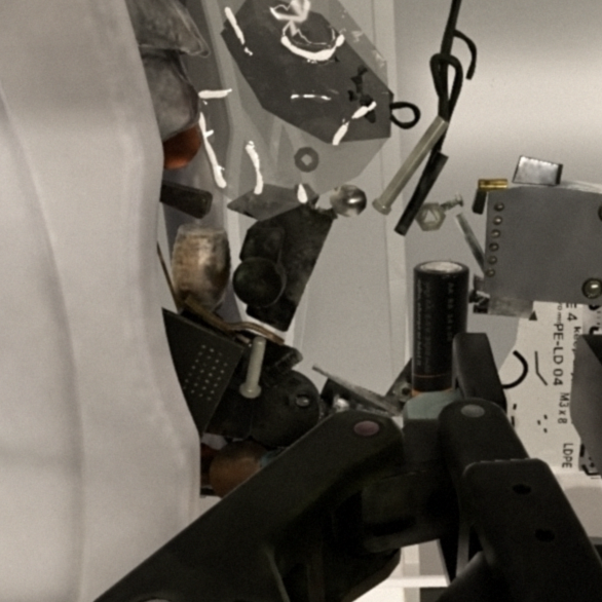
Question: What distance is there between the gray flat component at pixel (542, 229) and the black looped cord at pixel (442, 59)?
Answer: approx. 1.8 inches

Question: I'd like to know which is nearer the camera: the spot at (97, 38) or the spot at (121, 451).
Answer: the spot at (97, 38)

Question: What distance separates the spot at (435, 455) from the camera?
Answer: approx. 4.5 inches

